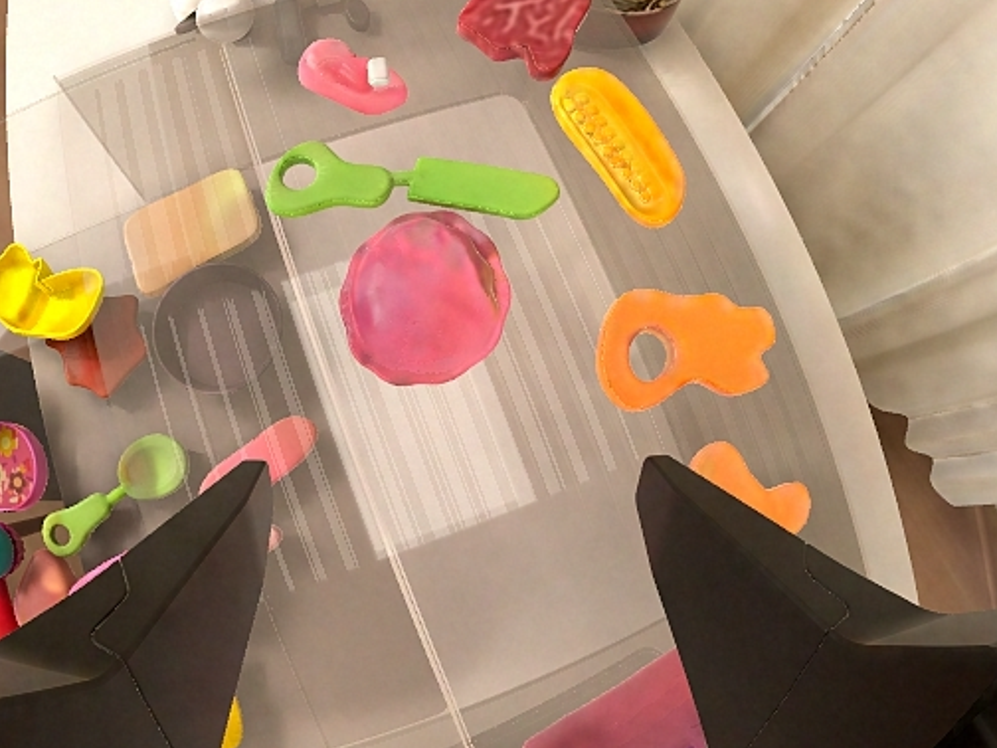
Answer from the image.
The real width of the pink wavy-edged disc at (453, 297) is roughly 5.4 centimeters.
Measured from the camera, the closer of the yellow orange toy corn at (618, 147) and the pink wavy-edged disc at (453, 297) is the pink wavy-edged disc.
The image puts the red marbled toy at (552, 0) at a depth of 21.9 centimeters.
